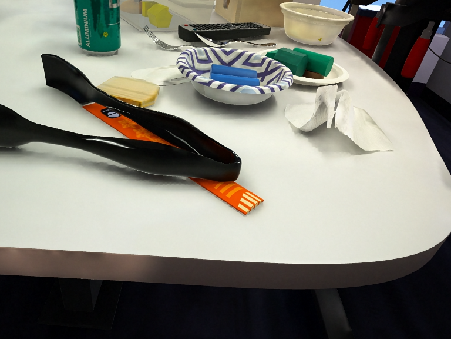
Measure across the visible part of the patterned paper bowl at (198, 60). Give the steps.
Physical size ~ 13.7 cm
Opposite edges: (178, 69), (291, 84)
Size in pixels = sqrt((291 - 178)**2 + (84 - 69)**2) = 114 px
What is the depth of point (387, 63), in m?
0.795
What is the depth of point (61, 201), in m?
0.253
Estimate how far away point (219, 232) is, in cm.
24.6
